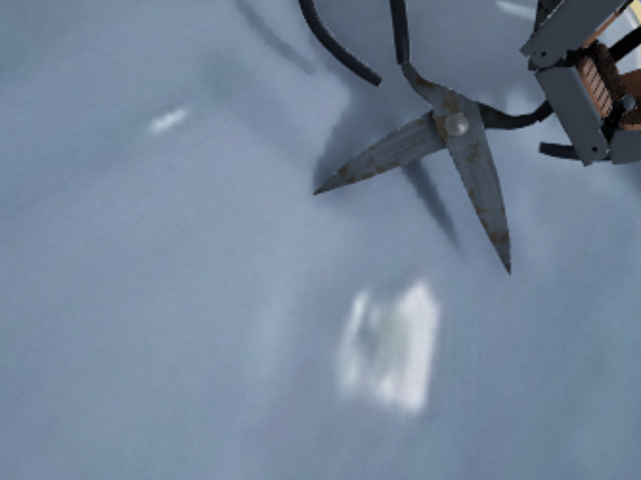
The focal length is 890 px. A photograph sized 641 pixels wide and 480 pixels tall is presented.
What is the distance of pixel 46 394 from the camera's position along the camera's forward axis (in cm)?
35.0

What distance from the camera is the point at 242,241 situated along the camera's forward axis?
0.398 meters

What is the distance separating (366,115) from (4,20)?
0.176 m

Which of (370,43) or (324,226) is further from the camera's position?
(370,43)

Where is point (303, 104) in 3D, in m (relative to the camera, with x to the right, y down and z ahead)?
(-0.008, -0.067, 0.435)

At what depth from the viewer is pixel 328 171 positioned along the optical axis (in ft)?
1.394

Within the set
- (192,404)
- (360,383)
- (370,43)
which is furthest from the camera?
(370,43)

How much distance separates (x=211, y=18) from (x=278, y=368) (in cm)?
17.7

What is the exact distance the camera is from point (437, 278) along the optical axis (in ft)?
1.381

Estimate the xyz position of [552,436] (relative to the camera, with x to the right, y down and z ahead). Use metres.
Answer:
(0.105, 0.089, 0.408)

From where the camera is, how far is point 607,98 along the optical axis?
373mm

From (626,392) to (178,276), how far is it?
21.9cm

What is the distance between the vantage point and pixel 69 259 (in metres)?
0.372

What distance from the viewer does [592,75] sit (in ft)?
1.199

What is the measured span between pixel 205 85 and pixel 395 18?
0.095 meters

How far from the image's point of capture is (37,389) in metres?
0.350

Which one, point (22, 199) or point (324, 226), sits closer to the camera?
point (22, 199)
